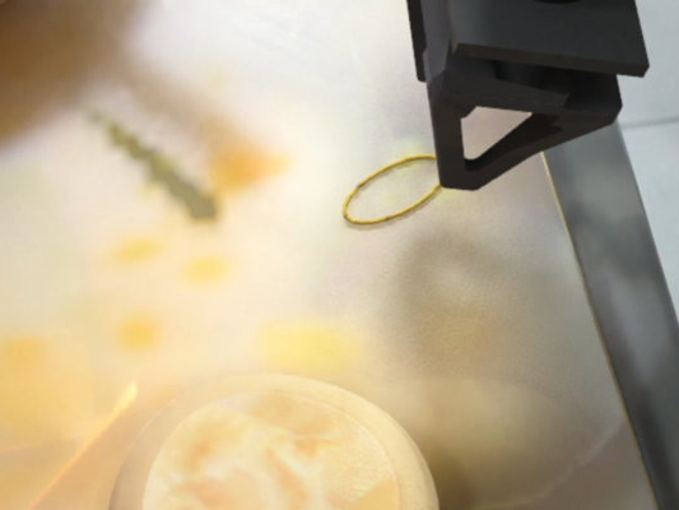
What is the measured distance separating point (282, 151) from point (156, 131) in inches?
2.08

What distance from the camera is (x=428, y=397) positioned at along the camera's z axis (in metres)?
0.751

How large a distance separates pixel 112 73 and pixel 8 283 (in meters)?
0.112

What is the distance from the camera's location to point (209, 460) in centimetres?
70.8

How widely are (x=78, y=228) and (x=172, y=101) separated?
0.240 ft

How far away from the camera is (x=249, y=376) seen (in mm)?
730

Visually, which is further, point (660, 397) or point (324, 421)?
point (660, 397)

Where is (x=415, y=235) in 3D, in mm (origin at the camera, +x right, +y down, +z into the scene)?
(30, -8, 796)

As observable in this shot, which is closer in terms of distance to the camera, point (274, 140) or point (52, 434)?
point (52, 434)

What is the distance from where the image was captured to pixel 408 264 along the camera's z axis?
78.8cm

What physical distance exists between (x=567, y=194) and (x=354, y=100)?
96 millimetres

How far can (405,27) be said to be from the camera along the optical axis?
0.859 m

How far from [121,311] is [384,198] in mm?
115

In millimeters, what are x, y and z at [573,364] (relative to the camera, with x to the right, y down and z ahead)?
(88, 41, 759)

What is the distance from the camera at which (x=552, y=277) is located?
0.783 m

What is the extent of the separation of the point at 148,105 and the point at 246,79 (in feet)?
0.139

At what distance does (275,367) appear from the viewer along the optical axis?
76.0 centimetres

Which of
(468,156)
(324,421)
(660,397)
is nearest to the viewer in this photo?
(324,421)

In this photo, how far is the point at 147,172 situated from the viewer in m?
0.816

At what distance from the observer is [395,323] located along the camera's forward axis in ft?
2.531

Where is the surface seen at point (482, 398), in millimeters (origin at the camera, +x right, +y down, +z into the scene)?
(53, 53, 751)

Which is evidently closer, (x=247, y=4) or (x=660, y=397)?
(x=660, y=397)

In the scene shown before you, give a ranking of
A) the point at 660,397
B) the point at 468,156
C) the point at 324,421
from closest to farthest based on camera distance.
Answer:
the point at 324,421 → the point at 660,397 → the point at 468,156
